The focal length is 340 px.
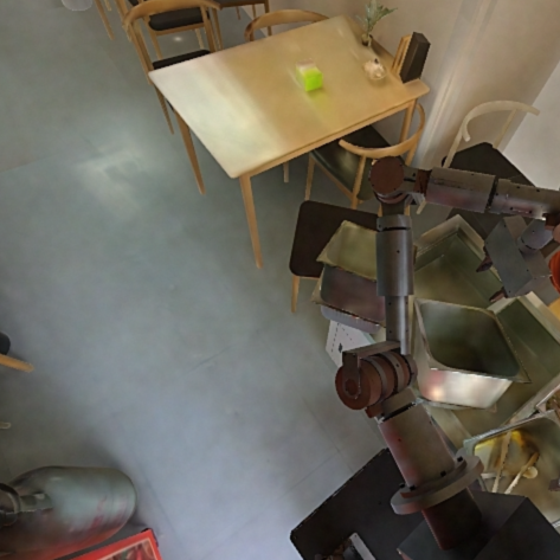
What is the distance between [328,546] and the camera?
3.774 feet

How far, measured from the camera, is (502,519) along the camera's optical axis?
0.41m

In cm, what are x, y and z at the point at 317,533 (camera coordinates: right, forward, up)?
(15.4, 117.7, -96.7)

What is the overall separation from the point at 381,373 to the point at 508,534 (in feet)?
0.98

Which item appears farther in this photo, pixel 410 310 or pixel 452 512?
pixel 410 310

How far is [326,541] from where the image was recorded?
1.16 m

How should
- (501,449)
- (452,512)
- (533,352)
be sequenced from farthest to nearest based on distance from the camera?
(533,352) > (501,449) > (452,512)

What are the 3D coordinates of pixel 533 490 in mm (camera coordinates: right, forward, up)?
(772, 820, -636)

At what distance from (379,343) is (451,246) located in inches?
38.68

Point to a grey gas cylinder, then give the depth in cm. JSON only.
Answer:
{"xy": [70, 519], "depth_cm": 120.2}

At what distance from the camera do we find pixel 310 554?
114.5 centimetres

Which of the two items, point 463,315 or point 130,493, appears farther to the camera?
point 130,493

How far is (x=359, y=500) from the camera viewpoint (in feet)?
3.99

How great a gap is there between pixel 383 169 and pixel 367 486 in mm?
1218

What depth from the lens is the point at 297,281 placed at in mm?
1775

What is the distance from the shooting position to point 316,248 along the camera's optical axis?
174.2cm

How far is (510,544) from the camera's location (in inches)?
14.94

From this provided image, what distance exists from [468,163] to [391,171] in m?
1.78
